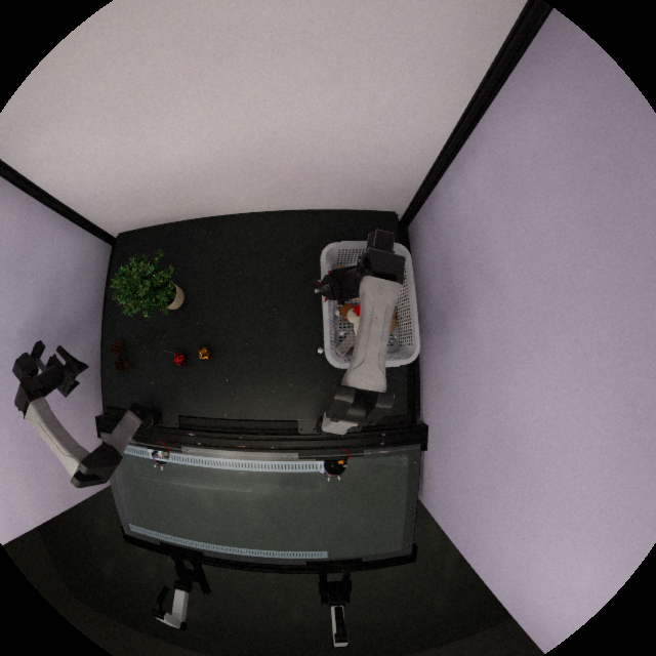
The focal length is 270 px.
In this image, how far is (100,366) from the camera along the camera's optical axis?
0.811 meters

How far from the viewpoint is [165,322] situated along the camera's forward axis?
0.812 metres

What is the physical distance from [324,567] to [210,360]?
0.865 m

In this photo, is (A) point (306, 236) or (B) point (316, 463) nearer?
(B) point (316, 463)

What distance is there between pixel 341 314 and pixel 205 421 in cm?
57.1

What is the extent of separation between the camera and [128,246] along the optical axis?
0.834 metres

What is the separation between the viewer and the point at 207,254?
0.844 metres

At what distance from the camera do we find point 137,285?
0.563 m

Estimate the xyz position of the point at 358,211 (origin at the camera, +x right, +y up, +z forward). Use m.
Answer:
(0.106, 0.408, 0.884)

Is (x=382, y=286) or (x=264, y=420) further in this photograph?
(x=264, y=420)

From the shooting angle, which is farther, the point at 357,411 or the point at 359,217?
the point at 359,217

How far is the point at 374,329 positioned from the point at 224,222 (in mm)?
727

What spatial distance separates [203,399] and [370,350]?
2.094 feet

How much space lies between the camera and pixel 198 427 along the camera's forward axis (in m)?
0.791

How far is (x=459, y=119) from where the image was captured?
0.428 m

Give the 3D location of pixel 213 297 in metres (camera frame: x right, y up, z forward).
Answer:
(-0.375, 0.099, 0.829)

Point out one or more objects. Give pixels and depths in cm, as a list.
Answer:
- light grey plastic basket [405,354]: 77.1 cm

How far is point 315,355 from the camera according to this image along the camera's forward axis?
32.45 inches
